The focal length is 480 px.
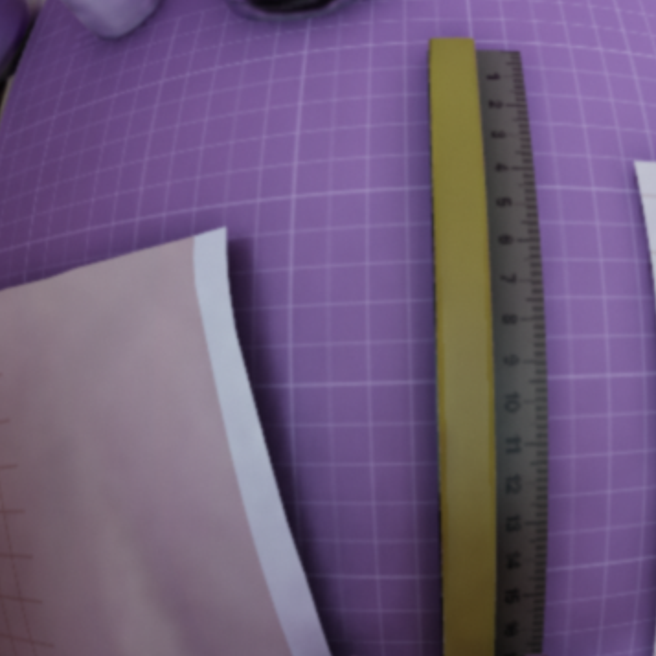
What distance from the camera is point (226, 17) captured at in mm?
143

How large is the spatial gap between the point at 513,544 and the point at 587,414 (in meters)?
0.037

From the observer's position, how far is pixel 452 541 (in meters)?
0.097

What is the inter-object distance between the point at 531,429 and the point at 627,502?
0.034m

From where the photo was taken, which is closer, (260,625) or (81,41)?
(260,625)

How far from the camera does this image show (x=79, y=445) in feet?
0.425

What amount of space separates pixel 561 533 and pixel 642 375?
0.149 ft

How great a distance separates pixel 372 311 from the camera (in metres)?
0.119

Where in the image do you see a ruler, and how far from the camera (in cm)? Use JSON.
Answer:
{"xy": [476, 151], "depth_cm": 10.7}

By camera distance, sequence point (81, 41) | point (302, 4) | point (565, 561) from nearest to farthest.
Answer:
point (565, 561)
point (302, 4)
point (81, 41)

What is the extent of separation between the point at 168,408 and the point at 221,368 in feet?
0.068

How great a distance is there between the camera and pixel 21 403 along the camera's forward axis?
0.139m

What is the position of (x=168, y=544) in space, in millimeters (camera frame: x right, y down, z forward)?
(-46, 57, 119)

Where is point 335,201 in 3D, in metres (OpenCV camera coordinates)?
(0.001, -0.033, 0.124)

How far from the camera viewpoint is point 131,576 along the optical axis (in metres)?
0.121

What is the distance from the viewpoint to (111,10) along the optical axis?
13.7 centimetres

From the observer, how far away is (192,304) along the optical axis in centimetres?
11.5

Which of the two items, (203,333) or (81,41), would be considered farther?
(81,41)
